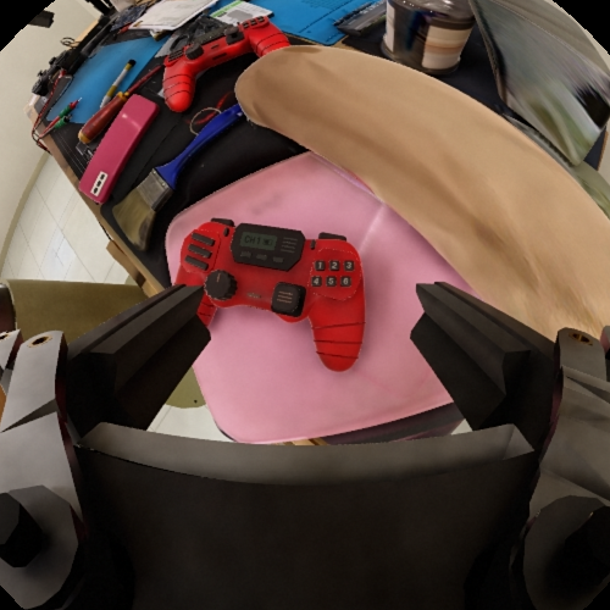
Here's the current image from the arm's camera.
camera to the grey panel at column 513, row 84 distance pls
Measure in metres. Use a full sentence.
The distance from the camera to the grey panel at column 513, row 84 is 0.167 metres.
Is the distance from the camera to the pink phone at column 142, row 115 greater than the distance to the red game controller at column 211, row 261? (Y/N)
Y
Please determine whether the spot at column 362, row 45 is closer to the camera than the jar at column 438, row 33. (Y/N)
N
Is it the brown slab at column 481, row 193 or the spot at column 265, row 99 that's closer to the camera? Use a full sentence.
Comparing the brown slab at column 481, row 193 with the spot at column 265, row 99, the nearer to the camera is the brown slab at column 481, row 193.
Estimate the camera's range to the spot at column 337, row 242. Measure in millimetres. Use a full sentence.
From where the picture was taken, the spot at column 337, row 242 is about 192 millimetres away.
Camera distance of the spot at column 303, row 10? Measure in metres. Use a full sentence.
The spot at column 303, row 10 has a depth from the camera of 0.244 metres.
